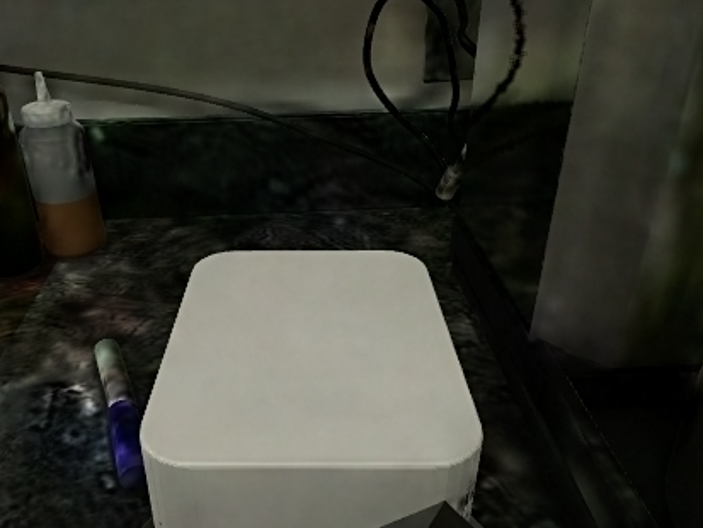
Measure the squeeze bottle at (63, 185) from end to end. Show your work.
Actual size ~ 16.4 cm
Endpoints: (35, 71), (82, 257)
Size in the image = sqrt((82 - 35)**2 + (257 - 71)**2) = 192 px
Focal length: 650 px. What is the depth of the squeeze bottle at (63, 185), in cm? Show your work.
Distance from the camera = focal length * actual size / size in the image = 650 * 16.4 / 192 = 55.5 cm
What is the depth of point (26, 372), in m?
0.454
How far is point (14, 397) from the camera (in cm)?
43.0
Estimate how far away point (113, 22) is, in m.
0.593
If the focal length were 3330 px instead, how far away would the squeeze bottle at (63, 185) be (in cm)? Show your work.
Distance from the camera = focal length * actual size / size in the image = 3330 * 16.4 / 192 = 284.4 cm
